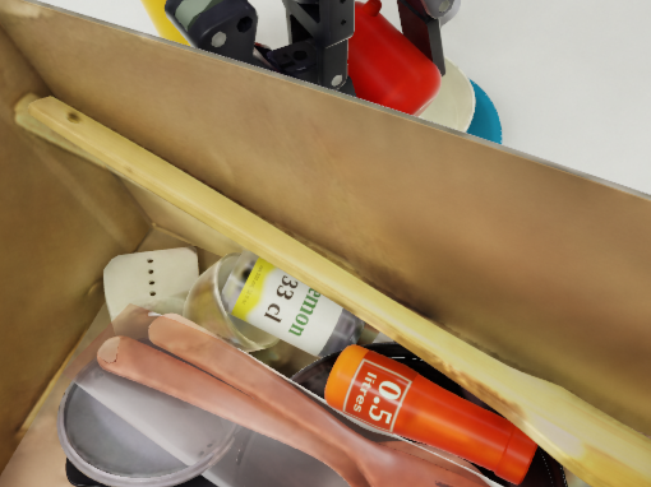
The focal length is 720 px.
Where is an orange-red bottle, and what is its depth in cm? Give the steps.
Position in the image: (435, 425)
Opposite edges: (331, 370), (532, 459)
Size in pixels = √((532 - 331)² + (459 - 370)²) = 220 px
True size ≈ 7.5 cm
Distance = focal length × true size / size in pixels = 720 × 7.5 / 220 = 24.5 cm
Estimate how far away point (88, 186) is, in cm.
29.6
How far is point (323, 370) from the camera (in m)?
0.290
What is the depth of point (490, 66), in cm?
37.9
